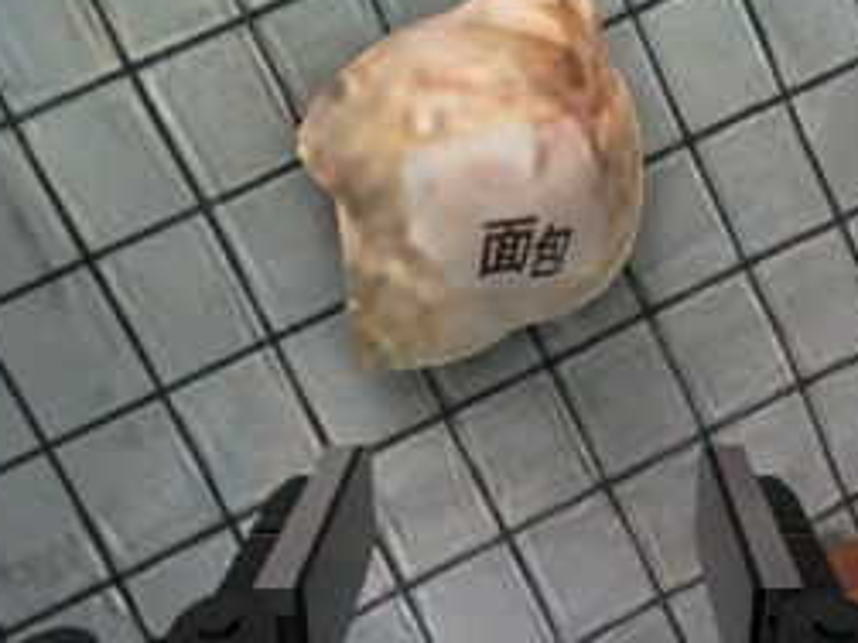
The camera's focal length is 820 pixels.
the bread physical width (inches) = 3.7
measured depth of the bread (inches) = 9.5
